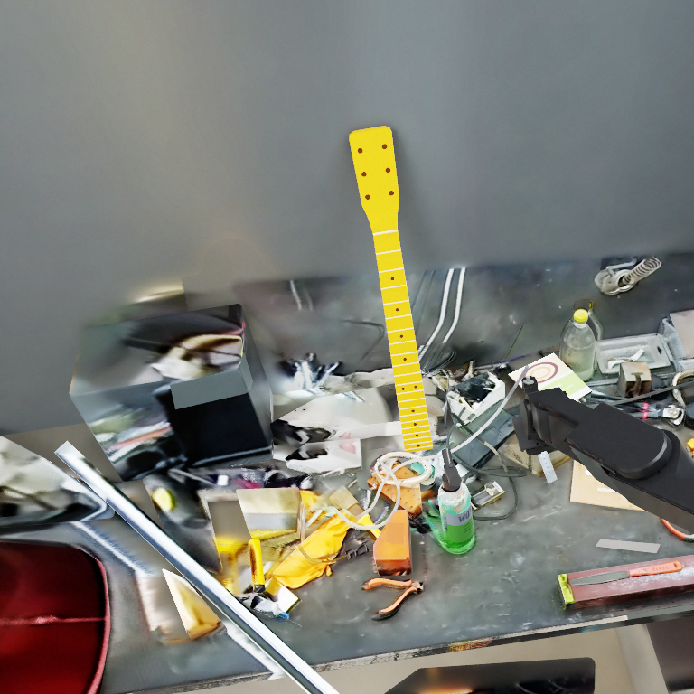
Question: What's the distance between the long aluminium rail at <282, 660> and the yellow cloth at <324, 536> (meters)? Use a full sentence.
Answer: distance from the long aluminium rail at <282, 660> to the yellow cloth at <324, 536> is roughly 0.23 m

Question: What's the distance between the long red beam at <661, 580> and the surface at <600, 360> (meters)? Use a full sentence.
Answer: distance from the long red beam at <661, 580> to the surface at <600, 360> is roughly 0.50 m

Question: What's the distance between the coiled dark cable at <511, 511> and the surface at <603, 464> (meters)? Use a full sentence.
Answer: distance from the coiled dark cable at <511, 511> to the surface at <603, 464> is roughly 0.40 m

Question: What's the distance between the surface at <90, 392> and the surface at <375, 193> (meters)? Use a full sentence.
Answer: distance from the surface at <90, 392> to the surface at <375, 193> is roughly 0.62 m

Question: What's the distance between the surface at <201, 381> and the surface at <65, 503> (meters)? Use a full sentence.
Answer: distance from the surface at <201, 381> to the surface at <65, 503> is roughly 0.41 m

